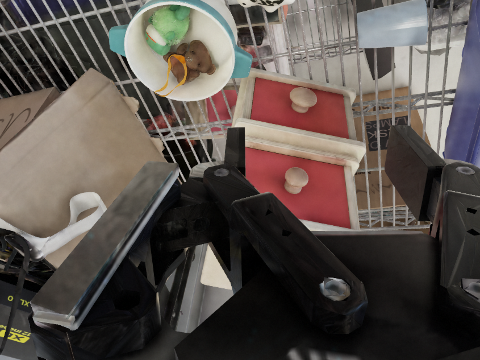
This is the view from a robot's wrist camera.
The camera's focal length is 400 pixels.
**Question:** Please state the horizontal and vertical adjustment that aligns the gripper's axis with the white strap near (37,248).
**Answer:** The sideways and vertical offset from the gripper's axis to the white strap near (37,248) is 265 mm left and 229 mm down.

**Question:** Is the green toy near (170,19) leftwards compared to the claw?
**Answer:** Yes

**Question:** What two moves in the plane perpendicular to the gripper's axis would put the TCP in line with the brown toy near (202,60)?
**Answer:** Aligning the claw with the brown toy near (202,60) in the gripper's own frame takes 81 mm left and 38 mm down.

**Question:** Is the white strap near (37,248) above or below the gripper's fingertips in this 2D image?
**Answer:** In the 2D image, the white strap near (37,248) is below the gripper's fingertips.

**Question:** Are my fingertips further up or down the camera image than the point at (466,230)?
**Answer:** In the camera image, the fingertips appear further up.

